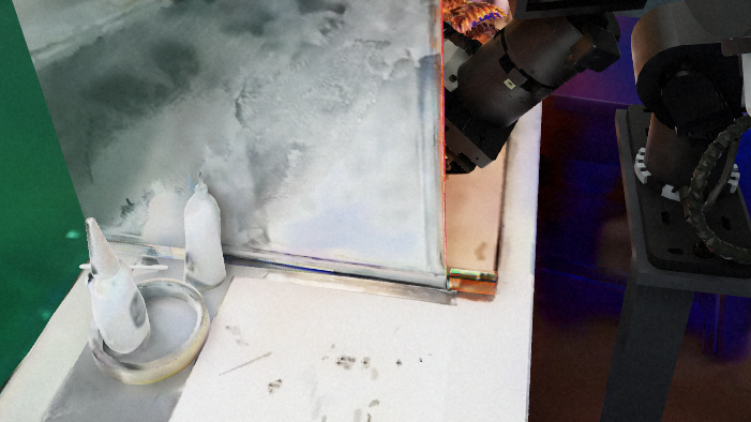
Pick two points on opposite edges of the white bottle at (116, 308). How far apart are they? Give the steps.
True size ≈ 3.7 cm
Opposite edges: (93, 316), (143, 299)
Size in the image = sqrt((143 - 93)^2 + (316 - 299)^2) = 53 px
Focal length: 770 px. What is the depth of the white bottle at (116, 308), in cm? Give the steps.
Distance from the camera = focal length * true size / size in the image = 770 * 3.7 / 53 = 53.8 cm
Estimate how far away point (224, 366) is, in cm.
52.7
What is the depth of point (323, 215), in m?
0.55
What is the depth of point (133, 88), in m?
0.54
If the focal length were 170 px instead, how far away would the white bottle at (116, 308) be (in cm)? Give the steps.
Distance from the camera = focal length * true size / size in the image = 170 * 3.7 / 53 = 11.9 cm
